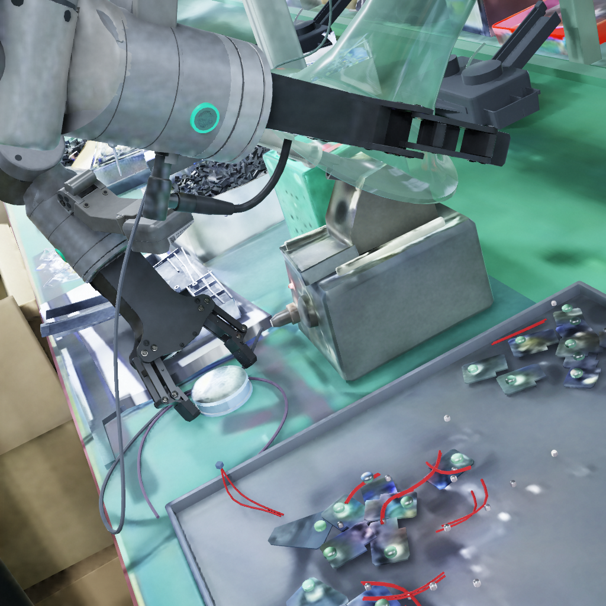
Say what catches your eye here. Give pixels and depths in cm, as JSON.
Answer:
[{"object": "round disc", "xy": [208, 395], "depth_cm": 75.2}]

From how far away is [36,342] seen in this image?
3.699 ft

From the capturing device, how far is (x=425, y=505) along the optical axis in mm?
577

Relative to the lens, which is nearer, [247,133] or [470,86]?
[247,133]

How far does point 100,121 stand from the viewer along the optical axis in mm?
353

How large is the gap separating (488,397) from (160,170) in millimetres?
350

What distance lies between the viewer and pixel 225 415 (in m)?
0.751

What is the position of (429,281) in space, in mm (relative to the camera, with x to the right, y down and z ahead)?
(105, -17, 720)

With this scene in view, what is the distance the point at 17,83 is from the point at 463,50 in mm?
1137

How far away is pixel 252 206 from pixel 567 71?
0.838 m

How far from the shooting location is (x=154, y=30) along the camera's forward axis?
0.359 meters

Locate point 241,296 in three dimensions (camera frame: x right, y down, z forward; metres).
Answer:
(-0.063, -0.007, 0.900)

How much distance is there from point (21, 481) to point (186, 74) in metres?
0.963

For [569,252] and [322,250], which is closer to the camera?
[322,250]

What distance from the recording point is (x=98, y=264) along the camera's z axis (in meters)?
0.733

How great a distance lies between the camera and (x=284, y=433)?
0.703m

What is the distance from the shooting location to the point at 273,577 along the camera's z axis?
56.6cm

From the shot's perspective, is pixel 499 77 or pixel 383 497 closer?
pixel 383 497
